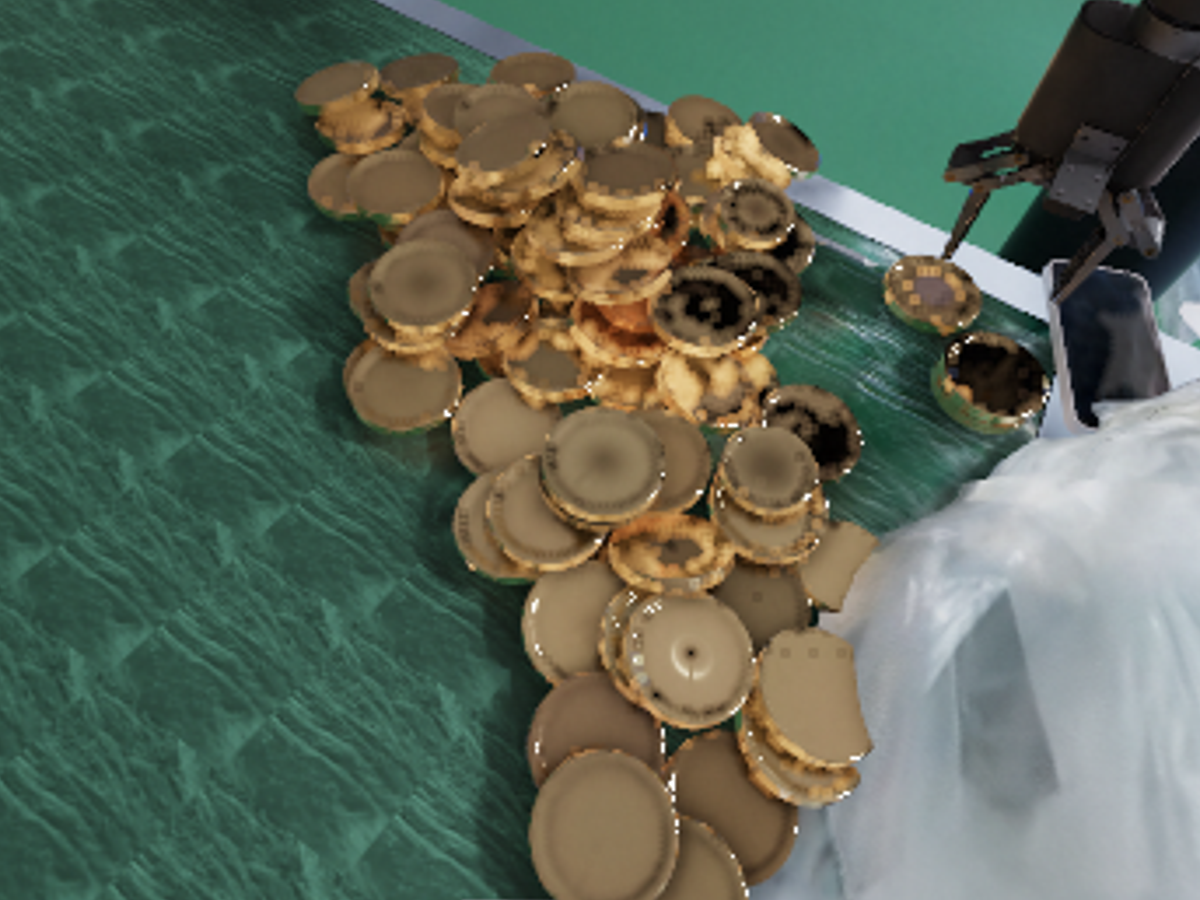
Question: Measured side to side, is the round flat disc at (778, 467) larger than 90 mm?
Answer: No

